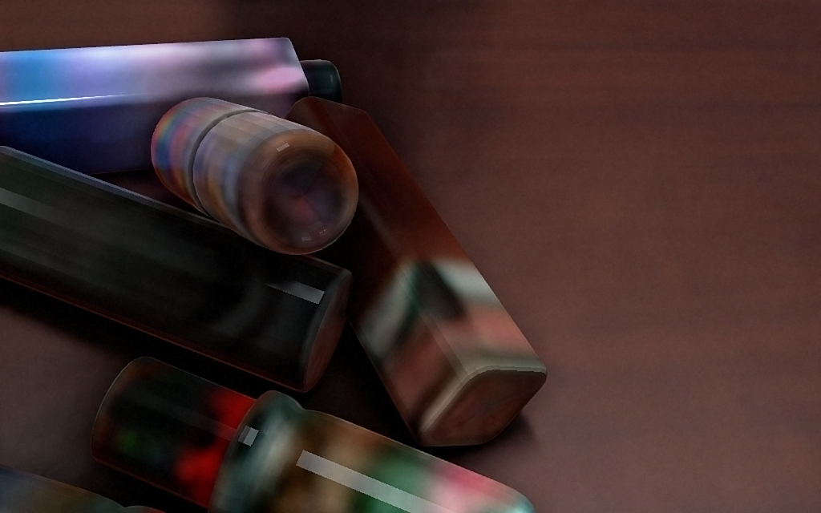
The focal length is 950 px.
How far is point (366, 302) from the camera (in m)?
0.16
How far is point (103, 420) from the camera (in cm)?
13.8
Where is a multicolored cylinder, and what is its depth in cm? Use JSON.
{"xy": [185, 430], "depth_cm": 13.6}
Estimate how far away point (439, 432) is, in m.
0.15
